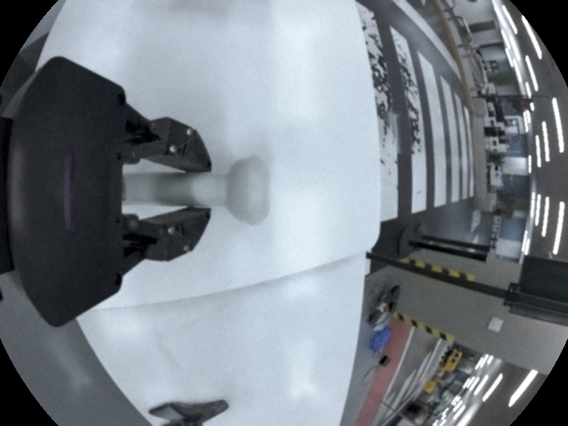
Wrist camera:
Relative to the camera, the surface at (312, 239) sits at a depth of 13.1 inches.
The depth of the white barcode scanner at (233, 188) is 6.6 inches.
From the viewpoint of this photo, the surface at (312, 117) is 12.1 inches away.
